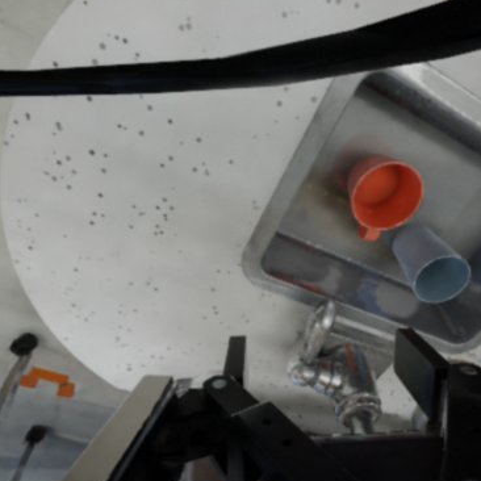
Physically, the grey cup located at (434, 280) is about 3.0 in in length.
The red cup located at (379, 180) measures 2.3 in across.
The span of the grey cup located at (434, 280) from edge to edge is 1.8 in.
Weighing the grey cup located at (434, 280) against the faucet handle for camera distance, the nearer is the faucet handle.
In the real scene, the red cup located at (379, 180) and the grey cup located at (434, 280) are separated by 4.2 in, point to point.
